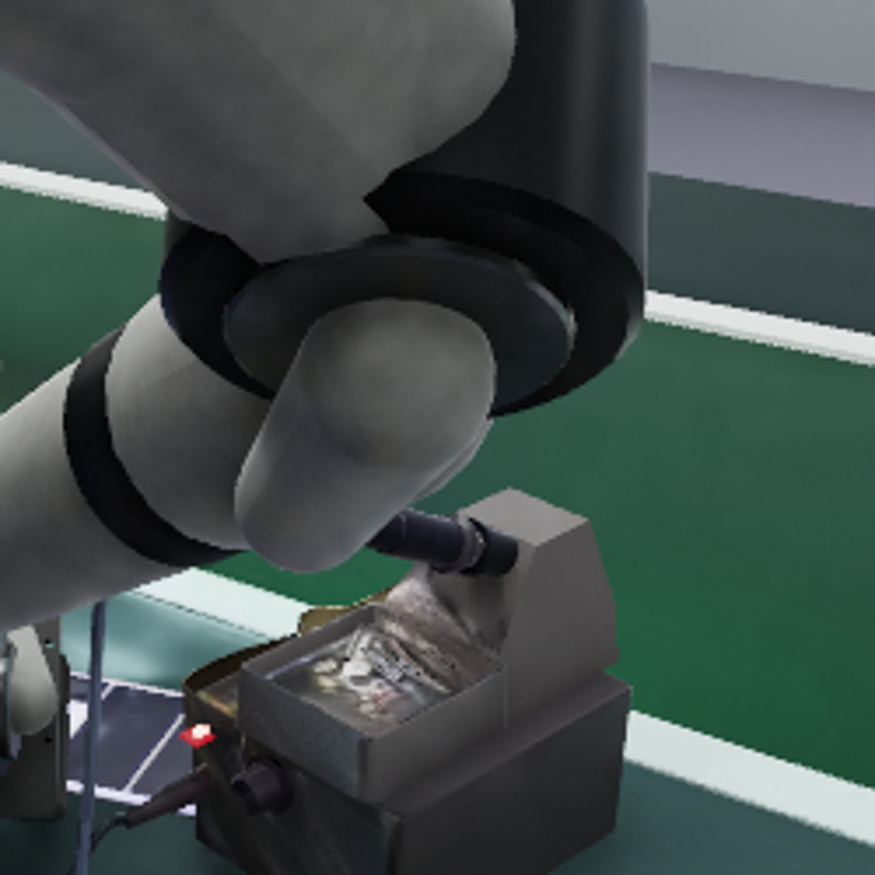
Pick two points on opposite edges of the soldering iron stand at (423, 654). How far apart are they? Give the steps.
Actual span ≈ 15.6 cm
Endpoints: (269, 747), (598, 550)
Span in the image = √((598 − 269)² + (747 − 550)²) = 383 px
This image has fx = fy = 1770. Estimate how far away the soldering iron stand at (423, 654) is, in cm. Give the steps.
Depth = focal length × actual span ÷ span in the image = 1770 × 15.6 ÷ 383 = 72.1 cm
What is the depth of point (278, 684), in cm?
68.4
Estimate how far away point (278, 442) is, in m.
0.339
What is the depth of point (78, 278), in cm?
138.5
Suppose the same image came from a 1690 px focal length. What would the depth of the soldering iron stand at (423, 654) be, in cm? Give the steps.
Depth = focal length × actual span ÷ span in the image = 1690 × 15.6 ÷ 383 = 68.8 cm
